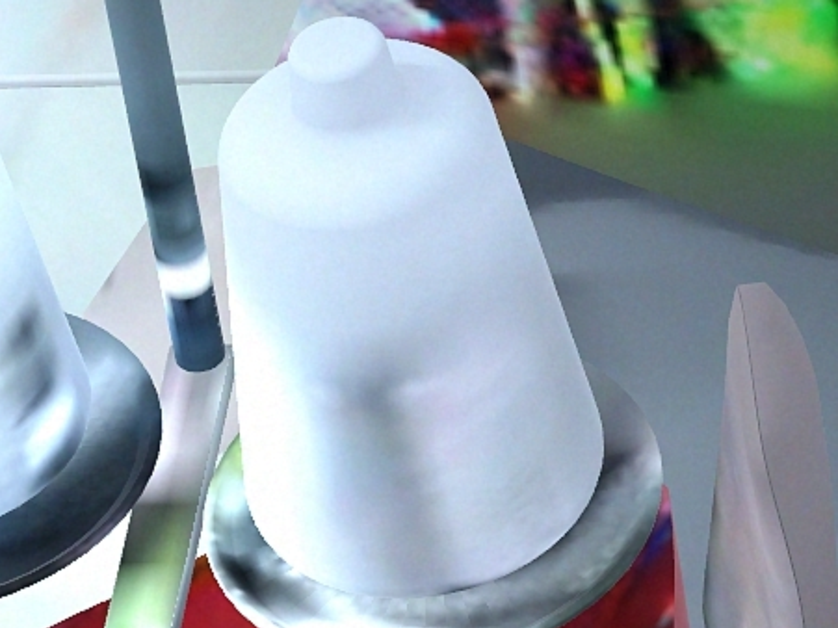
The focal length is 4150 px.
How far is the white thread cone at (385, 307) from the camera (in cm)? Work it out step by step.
Physical span: about 9.0 cm
Edges: (234, 358), (544, 255)
Span in pixels = sqrt((544 - 234)^2 + (358 - 255)^2) = 327 px
Depth = focal length * physical span / span in pixels = 4150 * 9.0 / 327 = 114.2 cm
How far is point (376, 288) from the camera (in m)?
1.106
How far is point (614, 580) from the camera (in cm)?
117.7
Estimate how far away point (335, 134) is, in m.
1.100
